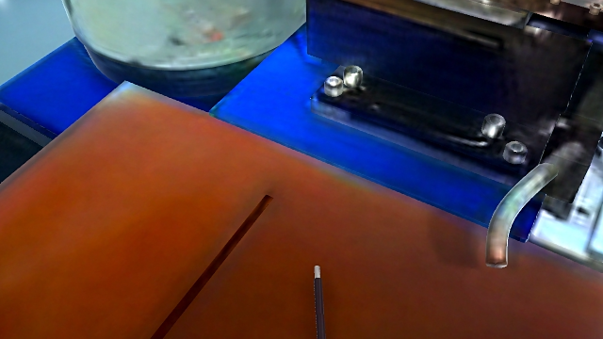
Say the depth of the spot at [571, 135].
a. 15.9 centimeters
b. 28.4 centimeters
b
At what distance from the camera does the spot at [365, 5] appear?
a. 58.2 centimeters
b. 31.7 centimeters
b
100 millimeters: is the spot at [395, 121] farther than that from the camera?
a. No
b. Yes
b
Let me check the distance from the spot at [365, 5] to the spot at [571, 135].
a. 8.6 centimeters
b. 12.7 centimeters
b
